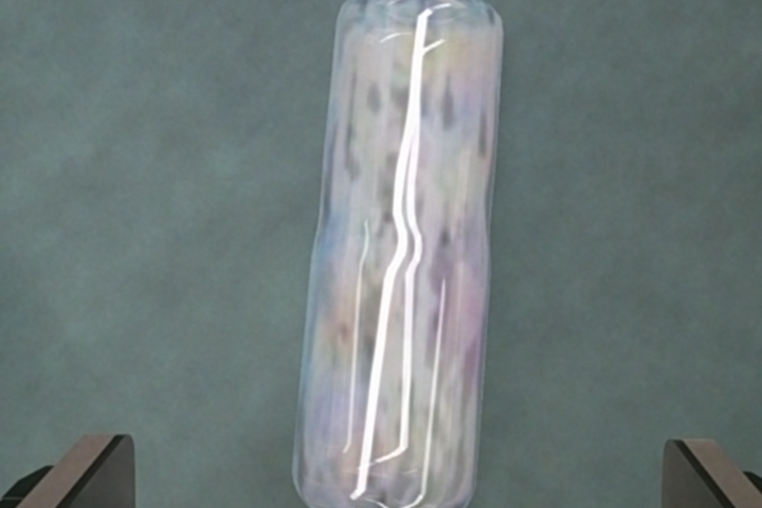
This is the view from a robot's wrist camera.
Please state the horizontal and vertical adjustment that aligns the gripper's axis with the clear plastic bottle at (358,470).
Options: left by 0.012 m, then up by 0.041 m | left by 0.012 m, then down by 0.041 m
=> left by 0.012 m, then down by 0.041 m
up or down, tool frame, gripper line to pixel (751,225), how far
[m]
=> up by 0.016 m
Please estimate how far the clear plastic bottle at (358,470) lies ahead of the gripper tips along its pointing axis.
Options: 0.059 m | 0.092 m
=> 0.092 m
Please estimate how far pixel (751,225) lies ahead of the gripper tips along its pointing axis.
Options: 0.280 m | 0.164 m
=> 0.164 m
